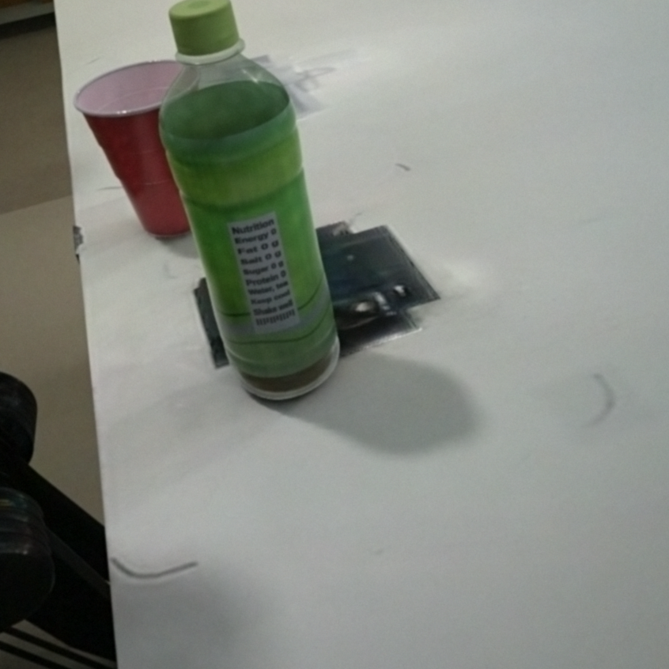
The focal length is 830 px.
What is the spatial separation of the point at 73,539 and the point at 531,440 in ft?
2.279

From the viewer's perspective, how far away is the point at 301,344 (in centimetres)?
45.3

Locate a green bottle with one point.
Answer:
(243,116)

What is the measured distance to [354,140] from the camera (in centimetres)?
71.8

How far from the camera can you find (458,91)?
2.507ft

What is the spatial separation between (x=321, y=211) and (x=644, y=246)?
23.8 cm

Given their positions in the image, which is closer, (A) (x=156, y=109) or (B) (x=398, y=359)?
(B) (x=398, y=359)

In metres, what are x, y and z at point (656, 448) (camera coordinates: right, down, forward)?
(0.161, 0.057, 0.413)

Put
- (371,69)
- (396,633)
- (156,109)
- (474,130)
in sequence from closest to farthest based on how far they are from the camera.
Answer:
(396,633)
(156,109)
(474,130)
(371,69)

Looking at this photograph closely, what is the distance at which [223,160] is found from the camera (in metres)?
0.375

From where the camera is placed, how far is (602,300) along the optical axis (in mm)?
505

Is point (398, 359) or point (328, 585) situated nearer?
point (328, 585)

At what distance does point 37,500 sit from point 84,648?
165 millimetres

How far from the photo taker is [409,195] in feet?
2.077

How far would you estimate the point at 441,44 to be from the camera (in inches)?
33.77

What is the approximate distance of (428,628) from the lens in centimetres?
36.0

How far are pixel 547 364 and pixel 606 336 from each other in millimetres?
42

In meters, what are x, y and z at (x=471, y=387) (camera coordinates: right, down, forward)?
(0.077, 0.029, 0.465)
